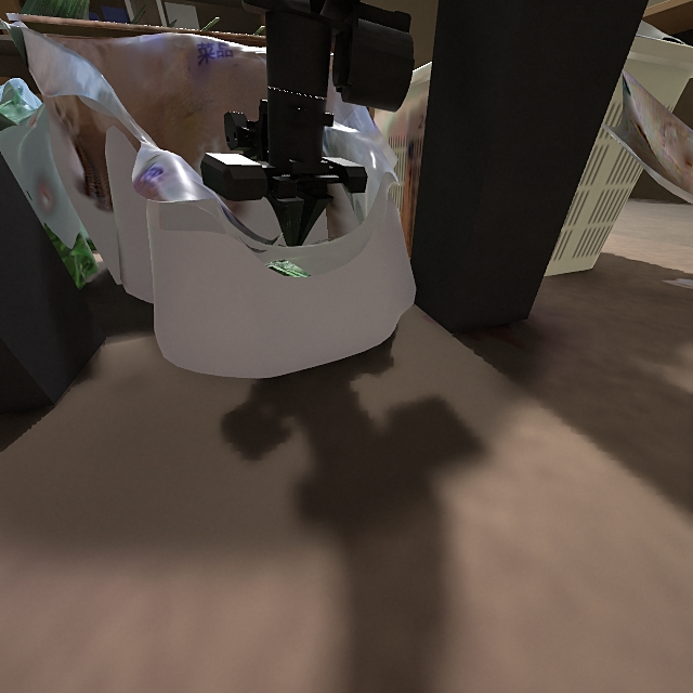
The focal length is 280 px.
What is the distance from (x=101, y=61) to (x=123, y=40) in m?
0.04

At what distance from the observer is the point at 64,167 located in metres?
0.42

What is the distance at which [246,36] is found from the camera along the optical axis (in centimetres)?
44.9

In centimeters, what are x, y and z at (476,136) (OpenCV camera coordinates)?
(14.1, -22.7, 30.4)

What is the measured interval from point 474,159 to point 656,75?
439mm

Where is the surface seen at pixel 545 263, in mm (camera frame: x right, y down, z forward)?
(279, -116, 394)

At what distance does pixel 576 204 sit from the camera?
0.54m

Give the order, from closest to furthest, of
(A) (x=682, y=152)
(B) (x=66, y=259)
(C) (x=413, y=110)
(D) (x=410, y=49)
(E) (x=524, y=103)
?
(D) (x=410, y=49) → (E) (x=524, y=103) → (A) (x=682, y=152) → (B) (x=66, y=259) → (C) (x=413, y=110)

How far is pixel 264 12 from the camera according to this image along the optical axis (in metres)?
0.23

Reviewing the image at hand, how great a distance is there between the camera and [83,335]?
359mm

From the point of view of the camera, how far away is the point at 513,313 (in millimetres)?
428

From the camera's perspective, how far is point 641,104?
0.40 m

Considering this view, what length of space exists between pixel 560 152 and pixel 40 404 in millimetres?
621

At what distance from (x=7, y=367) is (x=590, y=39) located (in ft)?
2.06

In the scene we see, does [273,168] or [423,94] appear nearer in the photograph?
[273,168]

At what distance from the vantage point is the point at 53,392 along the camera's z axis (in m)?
0.29

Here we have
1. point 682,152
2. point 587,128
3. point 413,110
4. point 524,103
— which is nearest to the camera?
point 524,103

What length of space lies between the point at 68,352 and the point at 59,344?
15 millimetres

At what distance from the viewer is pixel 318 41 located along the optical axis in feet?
0.77

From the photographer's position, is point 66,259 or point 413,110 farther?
point 413,110

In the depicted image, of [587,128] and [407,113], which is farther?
[407,113]

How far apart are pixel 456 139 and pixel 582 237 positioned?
446 millimetres

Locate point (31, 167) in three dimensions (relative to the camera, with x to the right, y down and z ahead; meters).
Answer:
(-0.565, -0.322, 0.504)
